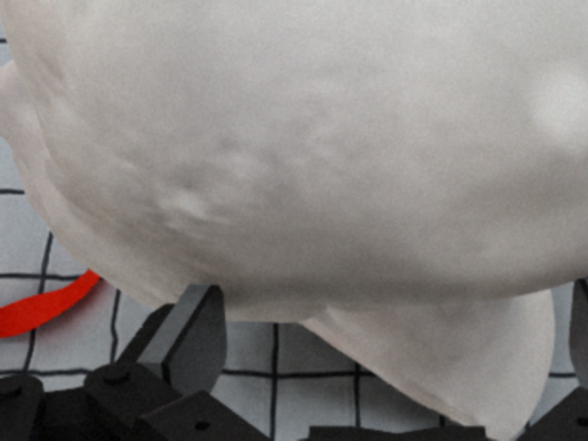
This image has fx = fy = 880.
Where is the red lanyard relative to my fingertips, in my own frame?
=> Left by 6.5 in, down by 3.6 in, forward by 6.2 in
